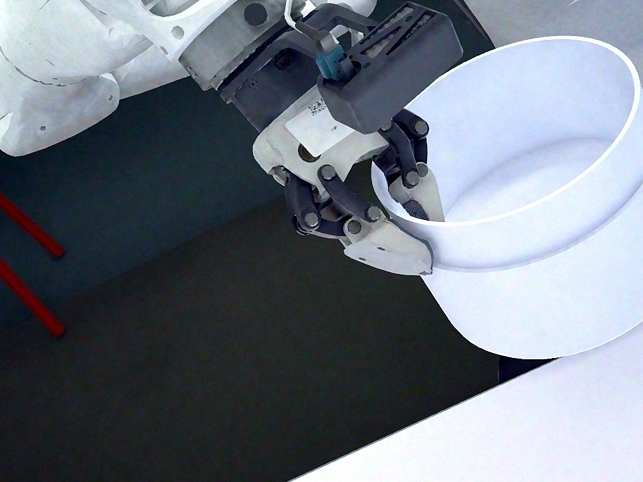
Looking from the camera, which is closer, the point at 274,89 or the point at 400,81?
the point at 400,81

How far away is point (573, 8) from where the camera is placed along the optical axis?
3.958 feet

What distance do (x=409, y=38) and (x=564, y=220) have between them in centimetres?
13.7

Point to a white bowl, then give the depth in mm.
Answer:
(604, 293), 779 mm

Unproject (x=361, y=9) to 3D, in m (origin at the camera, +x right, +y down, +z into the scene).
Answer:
(0.035, -0.200, 1.230)

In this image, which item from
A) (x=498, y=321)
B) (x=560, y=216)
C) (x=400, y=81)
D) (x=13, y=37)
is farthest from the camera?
(x=13, y=37)

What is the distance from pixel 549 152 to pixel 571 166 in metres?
0.020

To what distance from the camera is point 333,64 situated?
68.3 centimetres

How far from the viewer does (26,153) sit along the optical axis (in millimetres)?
1083

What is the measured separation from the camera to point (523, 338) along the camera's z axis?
803 millimetres

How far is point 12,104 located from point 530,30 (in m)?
0.461

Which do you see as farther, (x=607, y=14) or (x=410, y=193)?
(x=607, y=14)

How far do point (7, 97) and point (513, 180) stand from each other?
1.180 ft

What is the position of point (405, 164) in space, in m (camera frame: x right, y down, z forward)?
(0.046, -0.042, 0.783)

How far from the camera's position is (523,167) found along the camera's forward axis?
89.8 cm

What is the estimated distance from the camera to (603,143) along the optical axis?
875mm

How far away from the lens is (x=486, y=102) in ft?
2.885

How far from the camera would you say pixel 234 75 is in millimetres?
794
